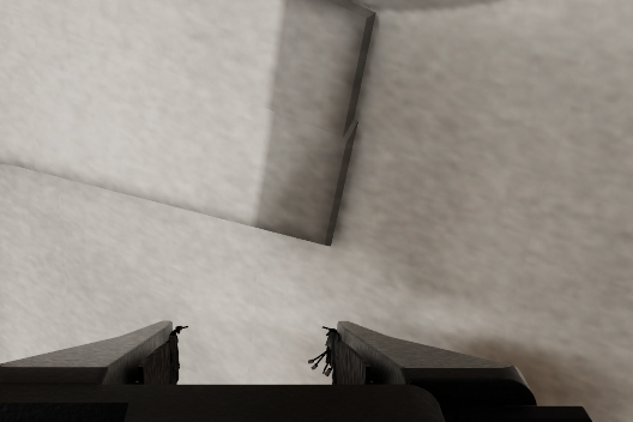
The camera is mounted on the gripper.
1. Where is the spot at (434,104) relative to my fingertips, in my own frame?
right by 4.2cm / up by 5.6cm / forward by 1.3cm
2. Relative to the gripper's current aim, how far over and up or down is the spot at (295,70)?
right by 1.0cm / up by 6.2cm
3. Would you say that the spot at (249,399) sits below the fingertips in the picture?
yes
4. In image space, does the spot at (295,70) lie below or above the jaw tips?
above
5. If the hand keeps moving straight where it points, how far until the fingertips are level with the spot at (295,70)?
2.6cm
